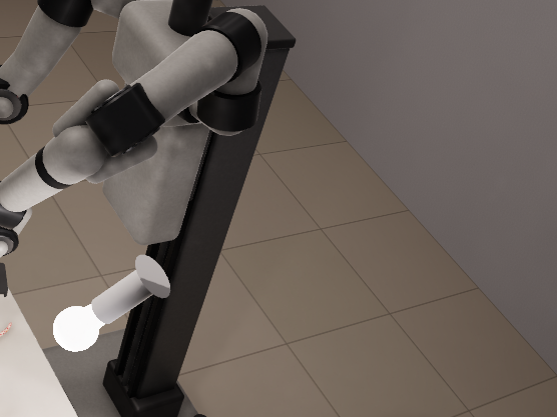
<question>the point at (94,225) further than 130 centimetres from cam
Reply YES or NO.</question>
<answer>YES</answer>
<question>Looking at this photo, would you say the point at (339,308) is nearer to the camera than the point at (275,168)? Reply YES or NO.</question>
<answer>YES</answer>
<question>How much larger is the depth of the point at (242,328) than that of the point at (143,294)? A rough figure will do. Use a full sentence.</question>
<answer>The depth of the point at (242,328) exceeds that of the point at (143,294) by 170 centimetres.</answer>
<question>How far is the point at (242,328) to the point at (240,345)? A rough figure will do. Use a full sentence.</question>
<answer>The distance of the point at (242,328) from the point at (240,345) is about 7 centimetres.</answer>
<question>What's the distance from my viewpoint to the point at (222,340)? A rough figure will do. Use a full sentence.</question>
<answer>In camera coordinates, the point at (222,340) has a depth of 278 centimetres.</answer>
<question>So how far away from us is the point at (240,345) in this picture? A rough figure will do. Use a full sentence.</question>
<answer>The point at (240,345) lies at roughly 279 centimetres from the camera.</answer>
